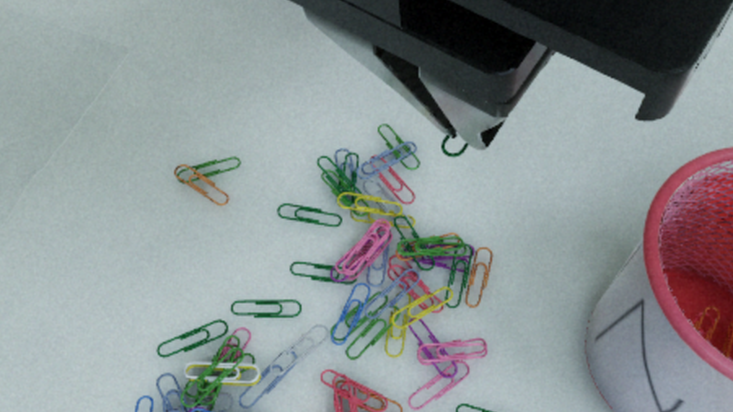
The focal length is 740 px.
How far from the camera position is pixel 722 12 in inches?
4.10

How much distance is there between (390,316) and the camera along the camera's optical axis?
1.079 ft

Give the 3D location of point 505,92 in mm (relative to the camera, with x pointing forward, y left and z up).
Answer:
(129, -24, 20)

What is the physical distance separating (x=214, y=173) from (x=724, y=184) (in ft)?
0.745

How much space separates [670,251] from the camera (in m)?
0.319

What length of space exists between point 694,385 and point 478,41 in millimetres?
177

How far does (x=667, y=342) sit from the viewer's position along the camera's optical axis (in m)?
0.247

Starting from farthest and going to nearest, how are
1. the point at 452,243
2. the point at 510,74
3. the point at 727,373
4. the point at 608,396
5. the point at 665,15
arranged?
the point at 452,243 > the point at 608,396 > the point at 727,373 > the point at 510,74 > the point at 665,15

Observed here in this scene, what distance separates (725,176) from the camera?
26.9cm

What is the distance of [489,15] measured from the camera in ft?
0.372

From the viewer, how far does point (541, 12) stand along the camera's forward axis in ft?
0.352

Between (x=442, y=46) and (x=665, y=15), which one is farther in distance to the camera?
(x=442, y=46)

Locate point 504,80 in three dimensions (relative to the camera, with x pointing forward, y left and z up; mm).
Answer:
(126, -23, 21)

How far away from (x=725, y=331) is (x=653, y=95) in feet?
0.834

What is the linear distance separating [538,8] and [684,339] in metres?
0.158

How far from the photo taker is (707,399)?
9.87 inches

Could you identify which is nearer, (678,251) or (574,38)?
(574,38)

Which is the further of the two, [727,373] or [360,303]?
[360,303]

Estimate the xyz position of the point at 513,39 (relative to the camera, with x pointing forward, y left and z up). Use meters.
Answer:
(0.127, -0.025, 0.028)

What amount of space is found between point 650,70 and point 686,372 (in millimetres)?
177

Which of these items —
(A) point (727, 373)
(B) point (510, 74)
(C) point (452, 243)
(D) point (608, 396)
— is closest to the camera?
(B) point (510, 74)

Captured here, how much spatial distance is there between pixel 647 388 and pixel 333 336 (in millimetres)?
130

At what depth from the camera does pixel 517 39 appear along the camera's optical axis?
0.416 feet
